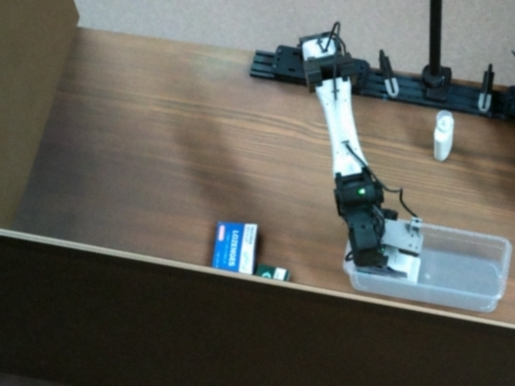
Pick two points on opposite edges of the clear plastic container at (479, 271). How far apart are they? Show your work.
Real span ~ 15.3 cm
Edge pixels: (419, 300), (433, 225)
Apparent span = sqrt((433 - 419)**2 + (300 - 225)**2) = 76 px
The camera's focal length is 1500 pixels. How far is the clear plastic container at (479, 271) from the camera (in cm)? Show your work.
Distance = focal length * real span / apparent span = 1500 * 15.3 / 76 = 302.0 cm
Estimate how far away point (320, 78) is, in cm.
273.6
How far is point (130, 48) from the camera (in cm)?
327.0
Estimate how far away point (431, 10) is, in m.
2.98
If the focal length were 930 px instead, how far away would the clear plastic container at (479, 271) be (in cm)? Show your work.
Distance = focal length * real span / apparent span = 930 * 15.3 / 76 = 187.2 cm
